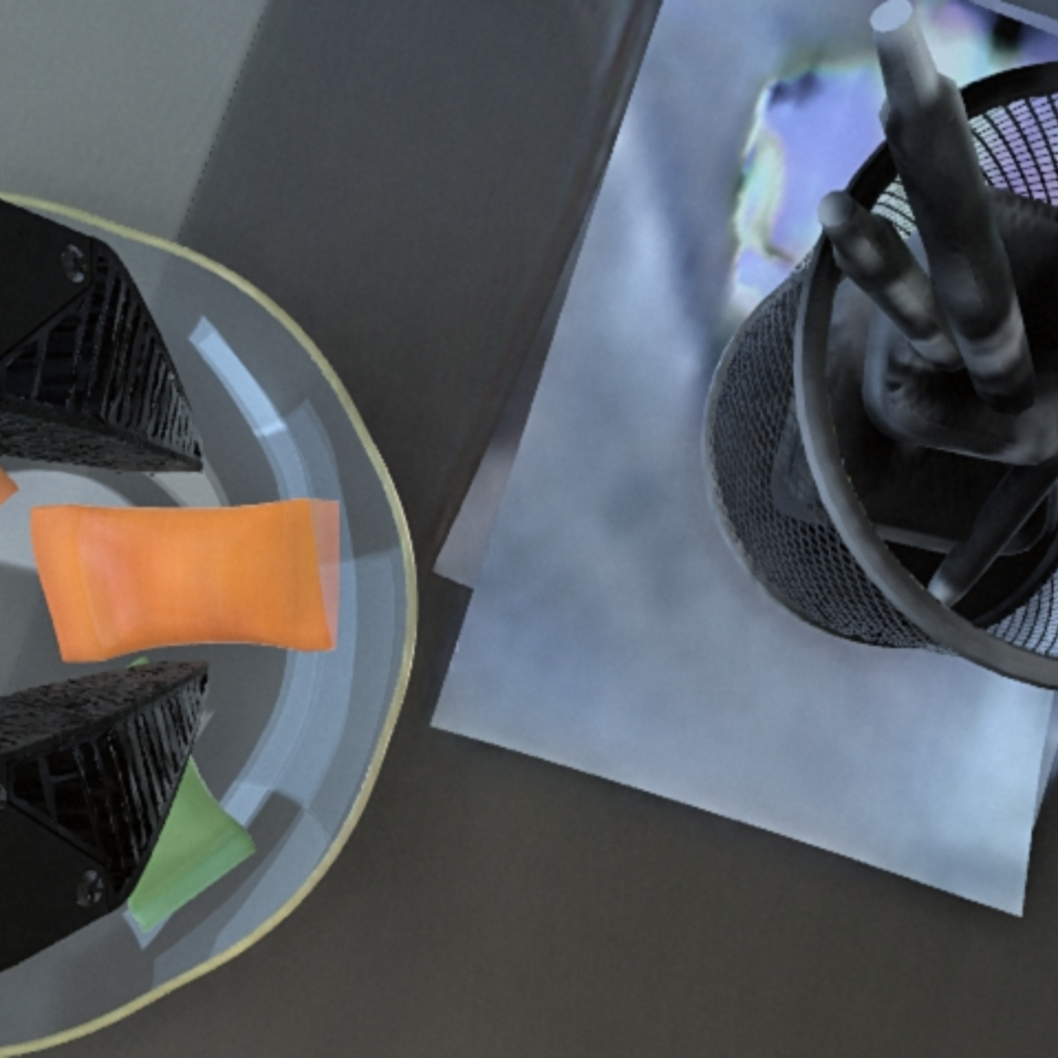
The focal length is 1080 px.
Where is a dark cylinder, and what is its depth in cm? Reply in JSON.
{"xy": [873, 234], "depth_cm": 14.1}
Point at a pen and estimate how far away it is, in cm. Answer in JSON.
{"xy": [962, 265], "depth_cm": 15.5}
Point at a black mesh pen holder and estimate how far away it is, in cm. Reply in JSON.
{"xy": [893, 439], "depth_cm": 21.2}
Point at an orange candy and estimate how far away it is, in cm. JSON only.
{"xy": [239, 576], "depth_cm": 21.0}
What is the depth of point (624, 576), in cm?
23.6
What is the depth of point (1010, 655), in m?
0.15
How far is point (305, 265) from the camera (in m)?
0.23
